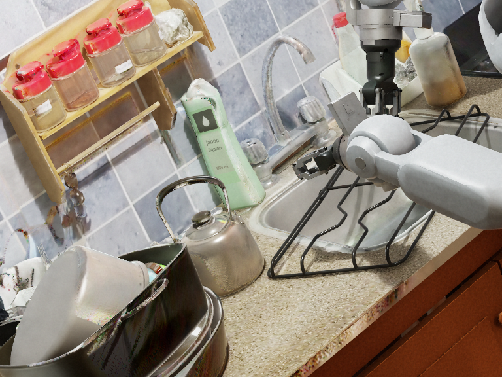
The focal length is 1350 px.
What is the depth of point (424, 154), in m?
1.832
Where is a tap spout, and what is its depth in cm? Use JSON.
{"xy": [273, 112], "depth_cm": 257.5}
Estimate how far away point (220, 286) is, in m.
2.233
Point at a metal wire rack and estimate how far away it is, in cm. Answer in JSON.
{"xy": [340, 168], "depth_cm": 249.5}
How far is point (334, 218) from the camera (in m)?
2.577
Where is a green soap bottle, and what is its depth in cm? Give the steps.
Pixel: (244, 177)
Edges: (203, 157), (237, 140)
Size in pixels = √((237 - 203)² + (157 - 140)²) = 38 px
Physical size ≈ 7.1 cm
Depth = focal length · physical size / size in pixels = 1350 · 7.1 / 38 = 252.2 cm
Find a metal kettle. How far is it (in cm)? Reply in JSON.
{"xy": [223, 273], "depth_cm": 222.4}
